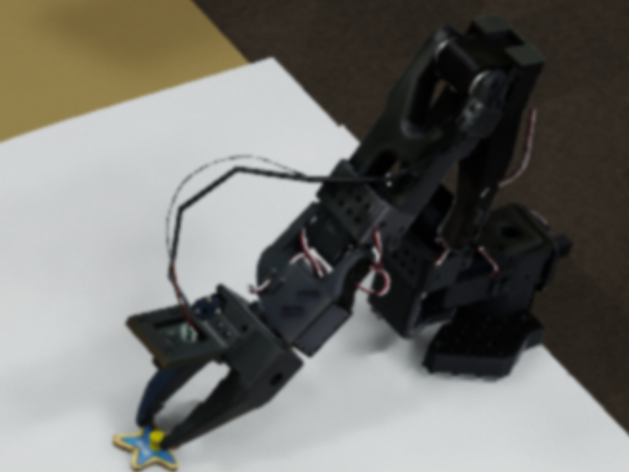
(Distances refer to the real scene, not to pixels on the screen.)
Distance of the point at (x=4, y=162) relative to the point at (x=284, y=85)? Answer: 0.22 m
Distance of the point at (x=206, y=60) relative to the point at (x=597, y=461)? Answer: 0.44 m
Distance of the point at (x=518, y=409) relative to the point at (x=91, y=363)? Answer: 0.28 m
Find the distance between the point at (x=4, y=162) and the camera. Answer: 2.12 m
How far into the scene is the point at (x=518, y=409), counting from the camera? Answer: 2.04 m
